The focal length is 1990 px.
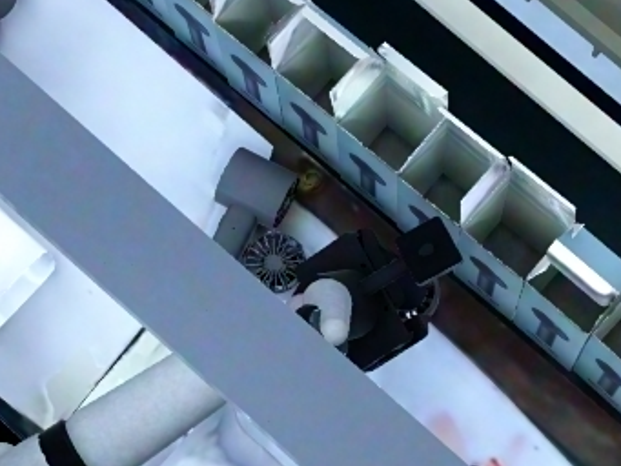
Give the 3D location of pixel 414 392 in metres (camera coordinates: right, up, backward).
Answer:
(0.093, -0.143, -1.783)

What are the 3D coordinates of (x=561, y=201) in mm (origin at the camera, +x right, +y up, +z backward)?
(199, 25, -1567)

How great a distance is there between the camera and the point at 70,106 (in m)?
1.86

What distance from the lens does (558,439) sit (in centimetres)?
177.2

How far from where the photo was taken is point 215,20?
170.4cm

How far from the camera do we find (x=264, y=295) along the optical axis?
1101 mm

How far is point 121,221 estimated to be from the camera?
1114mm

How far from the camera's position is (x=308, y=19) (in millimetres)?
1616

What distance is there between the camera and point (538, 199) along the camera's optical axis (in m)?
1.68

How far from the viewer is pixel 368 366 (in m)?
1.62

